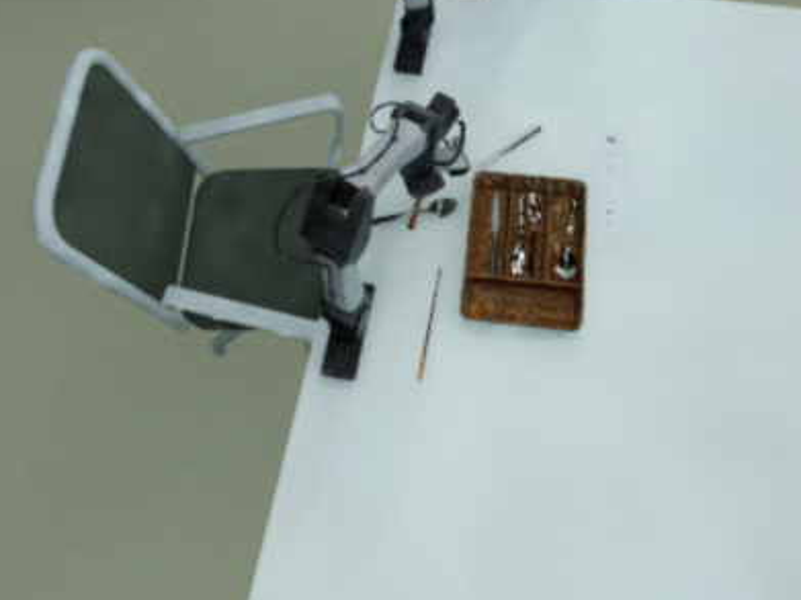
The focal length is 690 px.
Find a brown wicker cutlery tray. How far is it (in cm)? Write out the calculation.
Location: (552, 302)
Edge pixels: (520, 325), (535, 176)
Size in the image = sqrt((535 - 520)^2 + (325 - 176)^2) = 150 px
Real size ≈ 32.7 cm
Depth = focal length * real size / size in the image = 690 * 32.7 / 150 = 150.4 cm
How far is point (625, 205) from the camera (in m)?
1.512
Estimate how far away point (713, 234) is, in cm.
147.5
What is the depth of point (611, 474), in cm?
127.8
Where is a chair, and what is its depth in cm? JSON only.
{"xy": [101, 226], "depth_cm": 143.4}
